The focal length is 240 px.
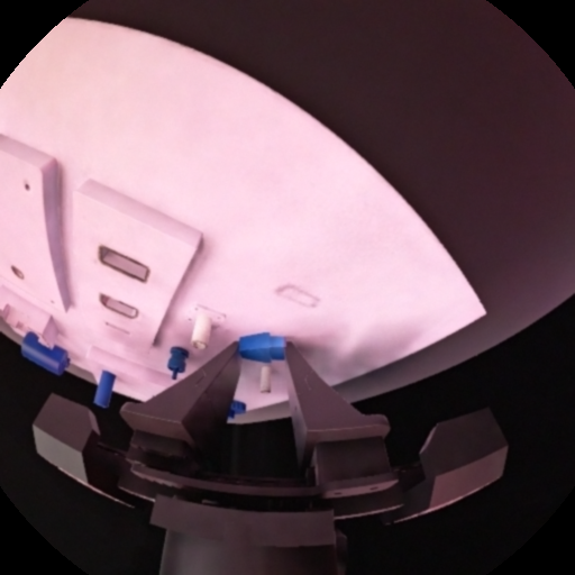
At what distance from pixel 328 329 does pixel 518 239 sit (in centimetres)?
11.6

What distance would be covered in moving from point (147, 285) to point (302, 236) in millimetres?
65

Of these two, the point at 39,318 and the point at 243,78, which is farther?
the point at 39,318

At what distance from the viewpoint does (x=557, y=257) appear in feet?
0.278

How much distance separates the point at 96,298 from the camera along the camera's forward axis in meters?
0.095

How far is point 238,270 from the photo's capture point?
0.093 m

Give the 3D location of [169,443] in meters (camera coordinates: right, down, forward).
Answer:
(-0.044, 0.058, 0.069)

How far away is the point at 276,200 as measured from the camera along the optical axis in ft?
0.228

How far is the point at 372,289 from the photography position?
0.101 meters

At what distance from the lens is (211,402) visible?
0.089 m

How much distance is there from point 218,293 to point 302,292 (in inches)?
1.48

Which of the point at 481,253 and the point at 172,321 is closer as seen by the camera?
the point at 481,253

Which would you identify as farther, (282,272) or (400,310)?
(400,310)

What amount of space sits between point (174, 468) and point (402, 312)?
0.126 m

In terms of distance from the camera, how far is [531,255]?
87 millimetres

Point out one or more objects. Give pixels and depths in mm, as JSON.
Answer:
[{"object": "blue stepped cylinder", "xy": [180, 354], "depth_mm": 150}, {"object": "blue block", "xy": [266, 353], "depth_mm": 128}, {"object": "blue short cylinder", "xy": [105, 384], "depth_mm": 173}]

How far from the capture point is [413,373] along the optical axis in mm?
216

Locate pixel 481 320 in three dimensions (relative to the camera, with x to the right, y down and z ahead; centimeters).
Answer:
(14.5, 2.5, 13.9)
